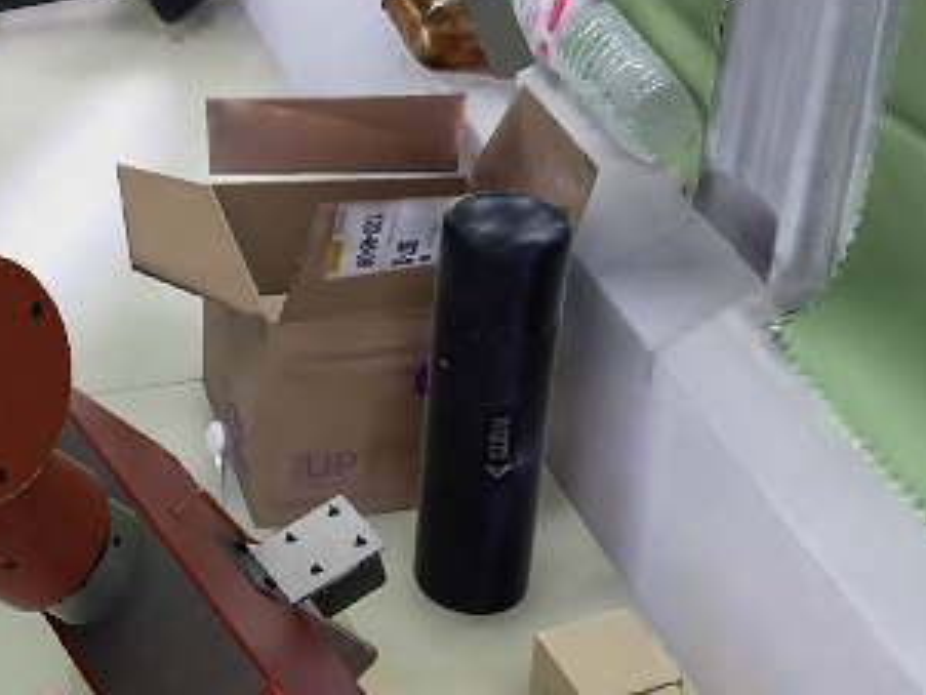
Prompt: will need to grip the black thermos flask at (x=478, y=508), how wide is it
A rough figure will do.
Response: 2 in.

